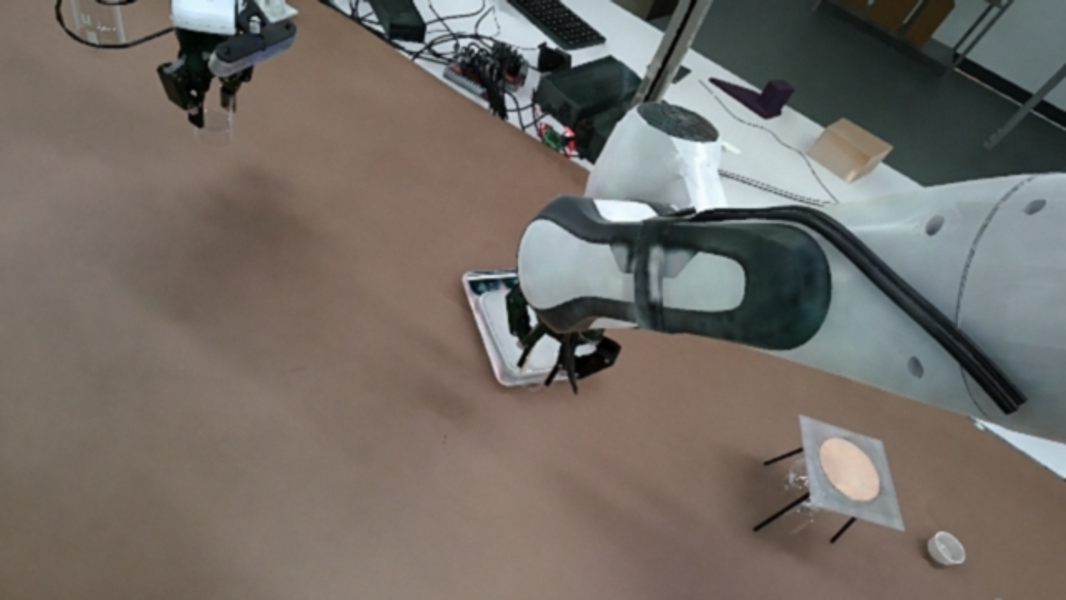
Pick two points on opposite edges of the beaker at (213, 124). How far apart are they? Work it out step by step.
True size ≈ 8.7 cm
Edge pixels: (212, 147), (215, 85)
Size in pixels = √((215 − 212)² + (147 − 85)²) = 62 px
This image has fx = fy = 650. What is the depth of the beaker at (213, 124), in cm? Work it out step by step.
Depth = focal length × true size ÷ size in pixels = 650 × 8.7 ÷ 62 = 91.2 cm
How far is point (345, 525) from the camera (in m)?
0.703
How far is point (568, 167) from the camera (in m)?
1.246
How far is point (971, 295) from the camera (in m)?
0.248
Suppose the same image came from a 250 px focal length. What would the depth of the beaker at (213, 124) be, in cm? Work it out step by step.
Depth = focal length × true size ÷ size in pixels = 250 × 8.7 ÷ 62 = 35.1 cm
